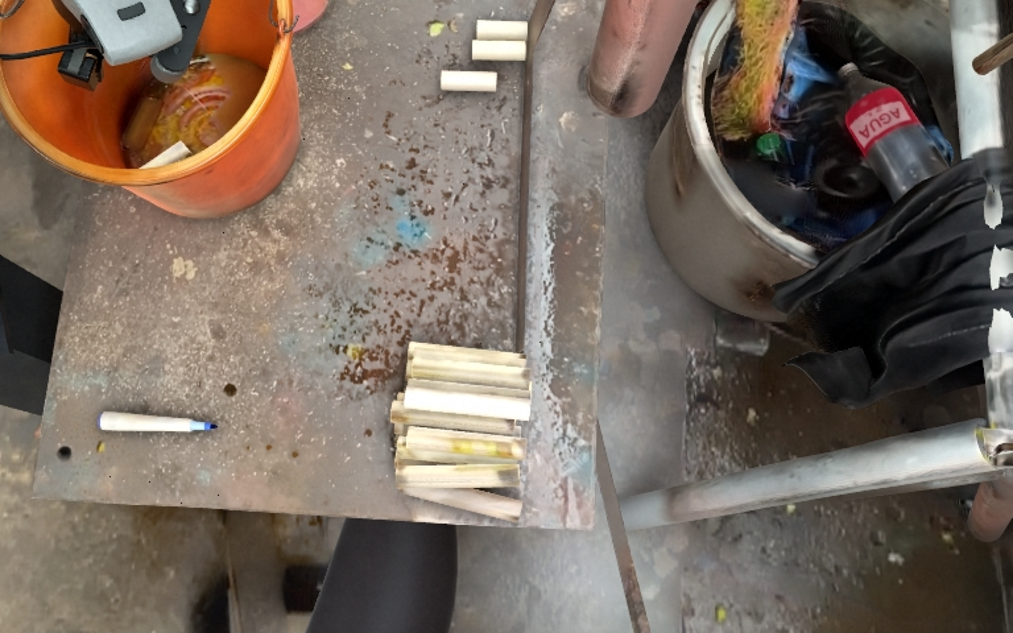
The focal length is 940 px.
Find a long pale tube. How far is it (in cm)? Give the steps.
Location: (499, 408)
Edges: (404, 397), (530, 410)
Apparent size = √((530 − 404)² + (410 − 397)²) = 127 px
True size ≈ 12.6 cm
Distance = focal length × true size ÷ apparent size = 940 × 12.6 ÷ 127 = 93.3 cm
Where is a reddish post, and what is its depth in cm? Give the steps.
Location: (625, 56)
Edges: (597, 33), (670, 64)
Apparent size = √((670 − 597)² + (64 − 33)²) = 79 px
True size ≈ 8.5 cm
Distance = focal length × true size ÷ apparent size = 940 × 8.5 ÷ 79 = 101.1 cm
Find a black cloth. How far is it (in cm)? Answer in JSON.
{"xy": [867, 315], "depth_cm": 134.9}
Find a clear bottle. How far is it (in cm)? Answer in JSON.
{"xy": [883, 137], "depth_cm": 148.5}
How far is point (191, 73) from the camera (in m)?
1.097
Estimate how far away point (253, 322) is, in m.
1.038
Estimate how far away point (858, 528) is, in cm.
176.7
